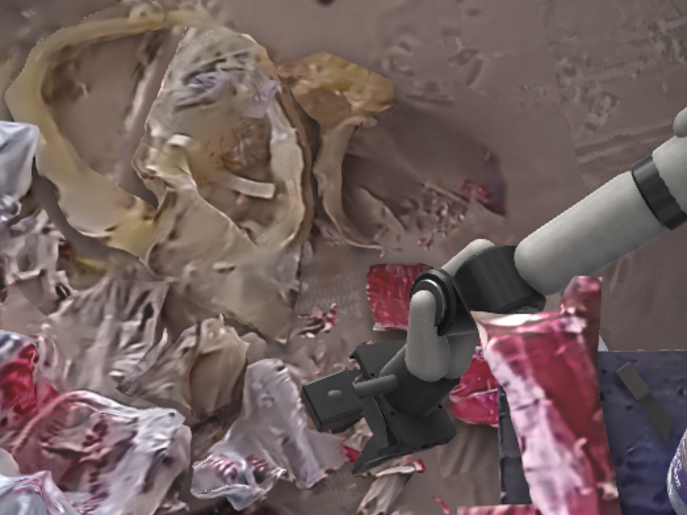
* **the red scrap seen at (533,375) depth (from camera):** 8.2 ft
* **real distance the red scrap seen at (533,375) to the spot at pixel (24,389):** 1.7 ft
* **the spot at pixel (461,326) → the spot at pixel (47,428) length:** 1.3 ft
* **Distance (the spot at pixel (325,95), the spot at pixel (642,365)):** 1.7 ft
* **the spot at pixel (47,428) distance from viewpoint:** 9.2 ft
